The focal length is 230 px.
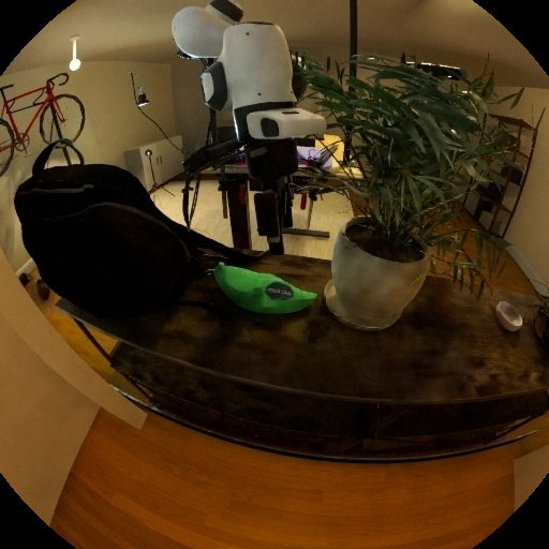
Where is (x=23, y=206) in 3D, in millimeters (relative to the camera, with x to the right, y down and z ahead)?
(-415, -112, 210)

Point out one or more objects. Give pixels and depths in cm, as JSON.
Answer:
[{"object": "black backpack", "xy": [73, 251], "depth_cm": 22.0}, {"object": "small white bowl", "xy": [513, 320], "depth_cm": 37.8}, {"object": "green potted plant", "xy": [373, 257], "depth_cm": 31.2}]

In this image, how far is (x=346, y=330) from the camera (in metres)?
0.412

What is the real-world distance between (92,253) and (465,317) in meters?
0.709

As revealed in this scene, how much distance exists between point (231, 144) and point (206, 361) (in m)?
0.341

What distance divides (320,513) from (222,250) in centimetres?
107.1

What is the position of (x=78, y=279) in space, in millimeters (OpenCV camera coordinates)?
(-285, 7, 256)

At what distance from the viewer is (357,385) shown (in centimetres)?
32.5

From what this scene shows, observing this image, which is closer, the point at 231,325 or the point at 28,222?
the point at 28,222

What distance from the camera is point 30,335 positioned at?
35.6 centimetres

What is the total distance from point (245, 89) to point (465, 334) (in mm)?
600

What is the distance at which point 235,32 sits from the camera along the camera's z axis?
0.554 feet

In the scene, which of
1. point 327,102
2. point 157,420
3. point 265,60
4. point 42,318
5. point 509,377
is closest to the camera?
point 265,60

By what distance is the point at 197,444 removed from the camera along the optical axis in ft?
2.680

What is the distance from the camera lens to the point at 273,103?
0.743 ft

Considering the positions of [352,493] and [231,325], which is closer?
[231,325]

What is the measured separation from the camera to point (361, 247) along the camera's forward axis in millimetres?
367

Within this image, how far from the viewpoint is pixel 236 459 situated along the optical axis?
2.550 feet
